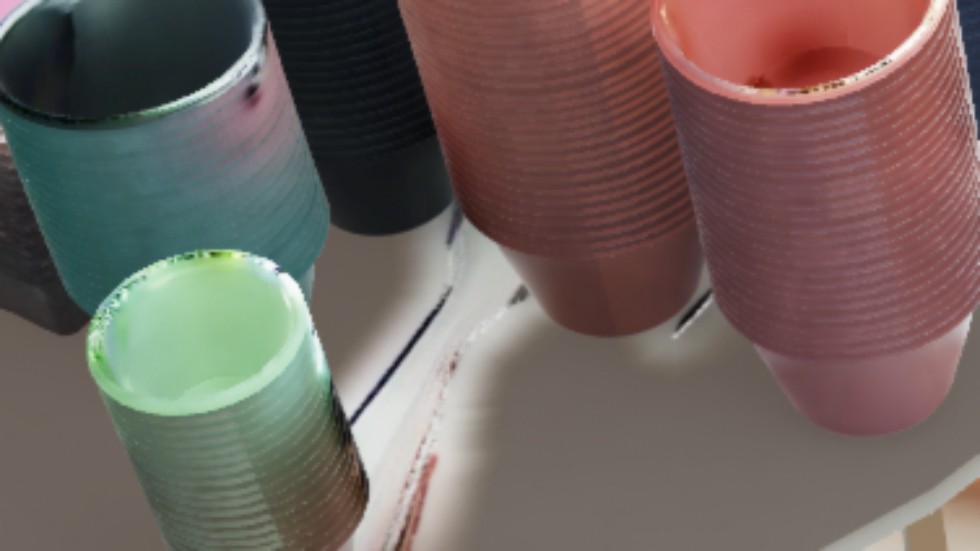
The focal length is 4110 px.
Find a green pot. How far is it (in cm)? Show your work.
Position in the image: (250, 305)
Endpoints: (91, 367), (303, 296)
Size in pixels = √((303 − 91)² + (367 − 296)²) = 224 px
Real size ≈ 21.8 cm
Depth = focal length × real size ÷ size in pixels = 4110 × 21.8 ÷ 224 = 400.0 cm
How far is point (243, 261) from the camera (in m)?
4.077
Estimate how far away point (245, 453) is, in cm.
398.4
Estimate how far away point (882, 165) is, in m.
3.956
